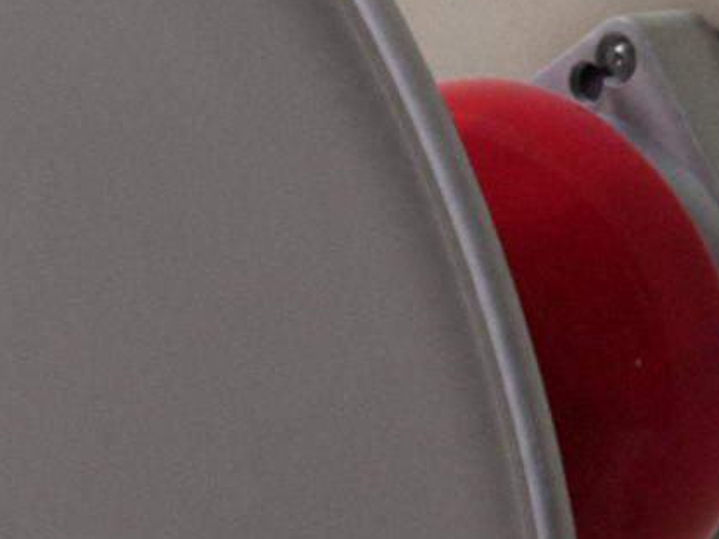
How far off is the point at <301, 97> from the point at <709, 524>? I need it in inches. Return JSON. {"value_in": 3.9}
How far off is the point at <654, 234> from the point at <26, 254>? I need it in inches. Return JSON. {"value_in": 3.3}
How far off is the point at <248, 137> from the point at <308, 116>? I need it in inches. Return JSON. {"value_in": 0.4}
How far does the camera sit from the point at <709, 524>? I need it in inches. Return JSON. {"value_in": 7.6}
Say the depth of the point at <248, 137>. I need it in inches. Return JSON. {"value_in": 5.6}
